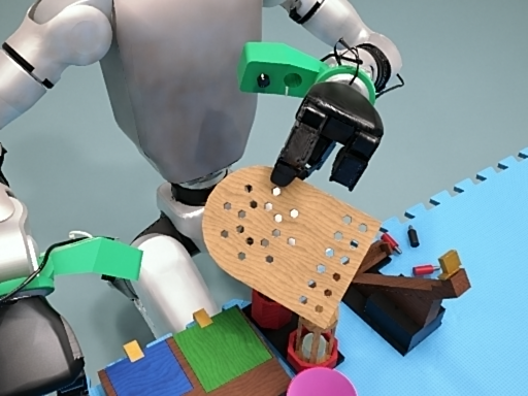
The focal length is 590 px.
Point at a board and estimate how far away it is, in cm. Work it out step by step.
Position in the image: (296, 278)
Edge pixels: (208, 197), (353, 276)
Span in pixels = sqrt((353 - 208)^2 + (276 - 197)^2) = 165 px
Physical span ≈ 17.4 cm
Distance = focal length * physical span / span in pixels = 590 * 17.4 / 165 = 62.2 cm
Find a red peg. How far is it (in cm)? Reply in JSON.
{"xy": [417, 271], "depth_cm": 83.7}
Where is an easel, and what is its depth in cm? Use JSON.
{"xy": [387, 310], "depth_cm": 74.8}
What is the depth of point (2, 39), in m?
2.029
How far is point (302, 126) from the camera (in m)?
0.570
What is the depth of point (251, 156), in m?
1.596
